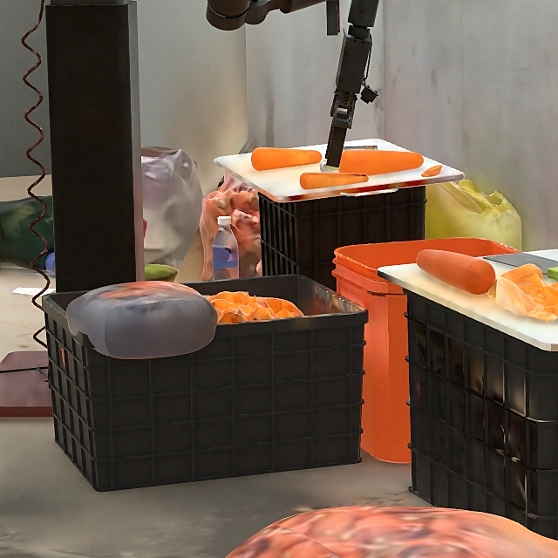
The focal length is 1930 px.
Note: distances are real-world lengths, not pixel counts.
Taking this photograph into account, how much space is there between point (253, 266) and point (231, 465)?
4.615ft

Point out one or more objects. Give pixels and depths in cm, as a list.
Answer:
- peeled carrot [477, 278]: 289.6 cm

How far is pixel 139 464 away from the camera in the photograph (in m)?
3.189

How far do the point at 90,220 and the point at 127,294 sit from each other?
580 mm

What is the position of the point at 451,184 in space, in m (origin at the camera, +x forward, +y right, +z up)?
(3.888, 0.348, 0.191)

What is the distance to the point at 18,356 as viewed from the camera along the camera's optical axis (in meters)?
4.039

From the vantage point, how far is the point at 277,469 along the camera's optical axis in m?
3.269

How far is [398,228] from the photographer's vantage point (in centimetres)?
365.7

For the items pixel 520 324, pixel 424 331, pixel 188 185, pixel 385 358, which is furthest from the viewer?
pixel 188 185

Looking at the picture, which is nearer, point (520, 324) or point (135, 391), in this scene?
point (520, 324)

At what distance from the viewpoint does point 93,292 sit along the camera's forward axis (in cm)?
321.3

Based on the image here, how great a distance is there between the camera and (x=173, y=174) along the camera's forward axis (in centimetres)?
485.8

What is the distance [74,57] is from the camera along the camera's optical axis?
3649mm

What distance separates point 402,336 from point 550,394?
557mm

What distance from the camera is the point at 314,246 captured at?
362.1 cm

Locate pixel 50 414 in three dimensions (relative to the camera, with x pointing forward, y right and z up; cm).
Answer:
(362.2, -43.0, -25.5)

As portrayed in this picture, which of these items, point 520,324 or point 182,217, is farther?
point 182,217

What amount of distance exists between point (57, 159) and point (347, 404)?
0.810 meters
